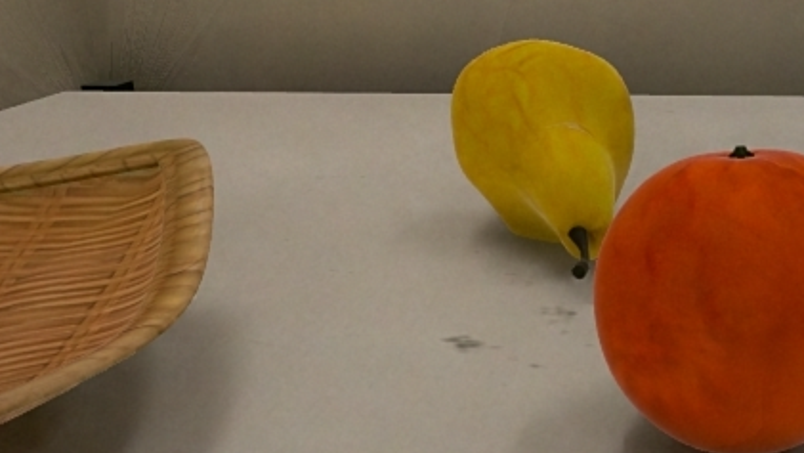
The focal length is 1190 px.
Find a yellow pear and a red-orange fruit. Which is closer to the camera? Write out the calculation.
Yellow pear: at (558, 102), depth ≈ 40.5 cm
Red-orange fruit: at (745, 268), depth ≈ 23.8 cm
Depths: 23.8 < 40.5
Answer: red-orange fruit
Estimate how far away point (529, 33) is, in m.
0.738
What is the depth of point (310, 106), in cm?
69.3
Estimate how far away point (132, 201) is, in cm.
35.4
